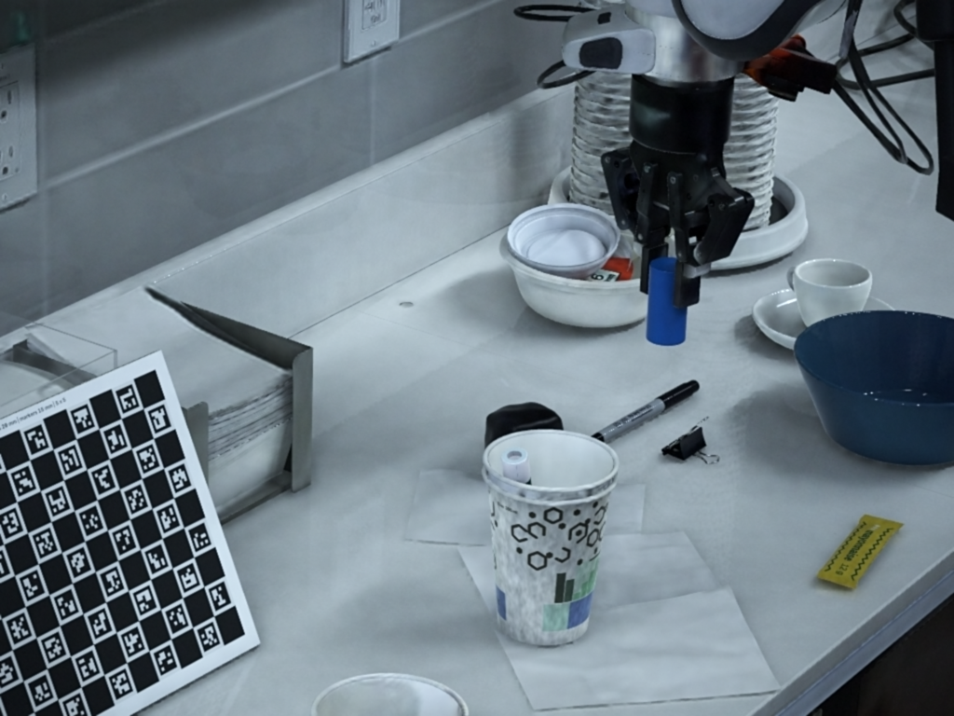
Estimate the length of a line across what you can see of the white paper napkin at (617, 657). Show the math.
Actual span ~ 16.5 cm
Edges: (516, 674), (753, 636)
Span in pixels = sqrt((753 - 516)**2 + (674 - 636)**2) = 240 px
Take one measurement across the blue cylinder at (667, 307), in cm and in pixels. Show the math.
Actual span ~ 6.5 cm
Edges: (665, 345), (670, 257)
Span in pixels = sqrt((670 - 665)**2 + (345 - 257)**2) = 88 px
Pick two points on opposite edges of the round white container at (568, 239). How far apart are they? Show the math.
Actual span ~ 9.2 cm
Edges: (510, 225), (614, 251)
Span in pixels = sqrt((614 - 510)**2 + (251 - 225)**2) = 107 px
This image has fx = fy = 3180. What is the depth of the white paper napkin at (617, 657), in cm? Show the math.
Distance = focal length * actual span / span in pixels = 3180 * 16.5 / 240 = 218.6 cm
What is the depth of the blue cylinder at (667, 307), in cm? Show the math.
Distance = focal length * actual span / span in pixels = 3180 * 6.5 / 88 = 234.9 cm
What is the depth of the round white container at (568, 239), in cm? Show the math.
Distance = focal length * actual span / span in pixels = 3180 * 9.2 / 107 = 273.4 cm
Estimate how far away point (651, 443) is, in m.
2.401
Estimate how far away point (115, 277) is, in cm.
237.3
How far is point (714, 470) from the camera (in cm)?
236.3
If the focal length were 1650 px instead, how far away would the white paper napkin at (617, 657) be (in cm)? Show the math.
Distance = focal length * actual span / span in pixels = 1650 * 16.5 / 240 = 113.4 cm
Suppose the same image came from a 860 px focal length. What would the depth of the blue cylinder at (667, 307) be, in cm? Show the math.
Distance = focal length * actual span / span in pixels = 860 * 6.5 / 88 = 63.5 cm
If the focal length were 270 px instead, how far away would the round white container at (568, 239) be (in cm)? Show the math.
Distance = focal length * actual span / span in pixels = 270 * 9.2 / 107 = 23.2 cm
